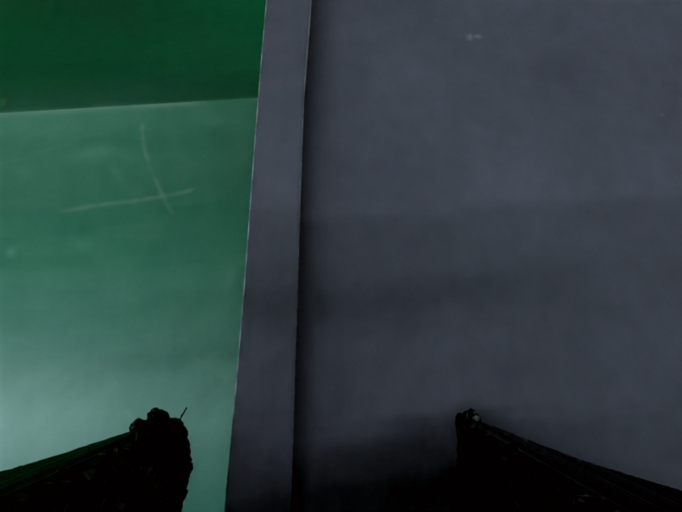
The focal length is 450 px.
[request] To center the gripper on the surface at 463,224, go left or right?
[reply] right
[request] To center the gripper on the surface at 375,14, go left or right?
[reply] right
[request] To center the gripper on the surface at 509,174, go left or right?
[reply] right
[request] What's the camera's distance to the surface at 509,174? Roughly is fine.
[reply] about 0.12 m
[request] How far forward until the jaws are level with the surface at 463,224? Roughly is fine.
[reply] about 0.03 m
[request] Please report the distance between the lens and the surface at 375,14. Roughly is fine.
[reply] about 0.13 m
